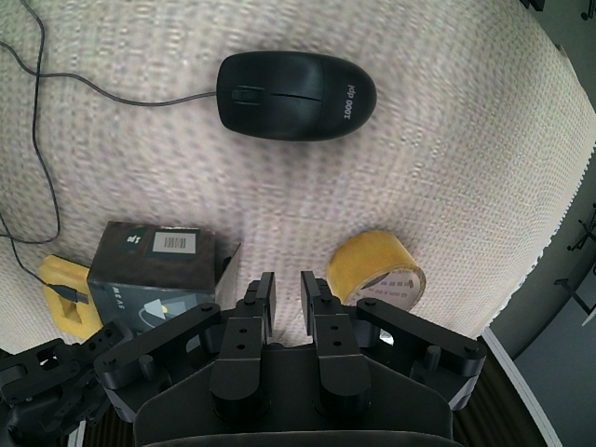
[request] Guess how far pixel x=117, y=184 is from the lens. Use a full sentence.
[reply] Pixel x=117, y=184 appears at a camera distance of 0.188 metres.
[request] what depth is pixel x=472, y=444 at
Use a full sentence.
[reply] Pixel x=472, y=444 sits 0.452 metres from the camera.
[request] Out of pixel x=33, y=122 and pixel x=47, y=368, which is closer in? Use a full sentence.
[reply] In the depth comparison of pixel x=33, y=122 and pixel x=47, y=368, the closer one is pixel x=47, y=368.
